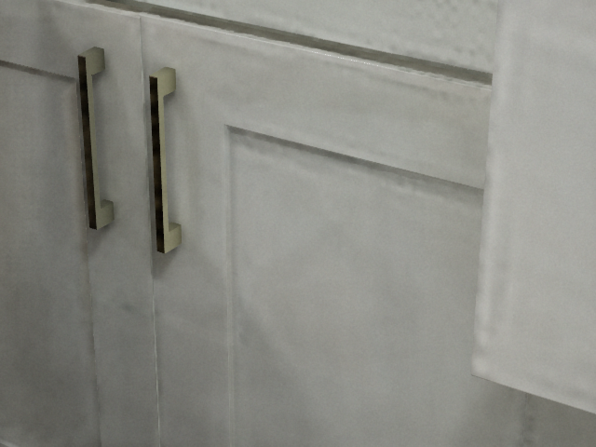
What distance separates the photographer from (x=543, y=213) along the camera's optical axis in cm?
54.9

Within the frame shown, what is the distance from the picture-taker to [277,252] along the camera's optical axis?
108.0cm

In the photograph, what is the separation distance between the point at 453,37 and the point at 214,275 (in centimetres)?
30.6

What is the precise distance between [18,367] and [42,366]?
0.032 metres

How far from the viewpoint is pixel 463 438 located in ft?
3.460

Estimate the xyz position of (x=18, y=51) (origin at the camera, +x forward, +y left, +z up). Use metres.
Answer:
(1.134, 0.227, 0.139)

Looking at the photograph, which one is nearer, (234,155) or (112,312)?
(234,155)

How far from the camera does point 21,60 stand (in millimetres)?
1136

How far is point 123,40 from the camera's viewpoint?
1.071 meters

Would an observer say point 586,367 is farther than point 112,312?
No

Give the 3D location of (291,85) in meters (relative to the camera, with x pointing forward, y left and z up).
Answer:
(1.006, 0.005, 0.099)

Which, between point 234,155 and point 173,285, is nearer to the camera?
point 234,155

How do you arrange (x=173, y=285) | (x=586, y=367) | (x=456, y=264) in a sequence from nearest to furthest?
(x=586, y=367) < (x=456, y=264) < (x=173, y=285)

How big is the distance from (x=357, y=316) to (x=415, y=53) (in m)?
0.223

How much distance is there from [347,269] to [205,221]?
12.7cm

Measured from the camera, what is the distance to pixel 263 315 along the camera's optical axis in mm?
1114

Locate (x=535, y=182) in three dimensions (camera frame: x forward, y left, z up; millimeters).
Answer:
(546, -92, 16)

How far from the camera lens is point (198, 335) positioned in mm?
1156

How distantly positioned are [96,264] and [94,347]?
0.086 meters

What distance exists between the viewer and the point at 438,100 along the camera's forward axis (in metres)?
0.946

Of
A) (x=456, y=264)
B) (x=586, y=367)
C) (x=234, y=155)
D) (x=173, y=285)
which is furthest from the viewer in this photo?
(x=173, y=285)

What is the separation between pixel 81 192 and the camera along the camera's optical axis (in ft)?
3.823

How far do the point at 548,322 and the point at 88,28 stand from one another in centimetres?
61.0
